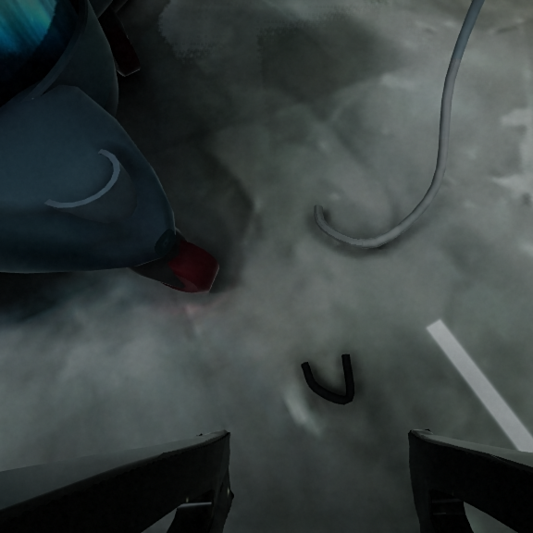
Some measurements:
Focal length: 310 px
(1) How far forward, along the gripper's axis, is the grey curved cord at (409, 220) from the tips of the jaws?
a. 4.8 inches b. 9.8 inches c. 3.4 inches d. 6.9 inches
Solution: a
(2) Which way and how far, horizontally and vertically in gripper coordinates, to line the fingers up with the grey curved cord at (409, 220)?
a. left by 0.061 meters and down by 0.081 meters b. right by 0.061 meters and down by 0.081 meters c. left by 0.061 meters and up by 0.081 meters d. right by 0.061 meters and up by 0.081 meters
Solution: d
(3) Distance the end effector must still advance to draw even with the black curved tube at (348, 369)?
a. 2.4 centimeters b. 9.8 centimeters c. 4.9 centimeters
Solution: b
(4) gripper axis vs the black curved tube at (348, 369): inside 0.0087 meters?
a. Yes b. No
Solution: b
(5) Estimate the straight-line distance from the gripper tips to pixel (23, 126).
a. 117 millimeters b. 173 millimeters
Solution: b
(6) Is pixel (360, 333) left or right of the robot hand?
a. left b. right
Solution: b
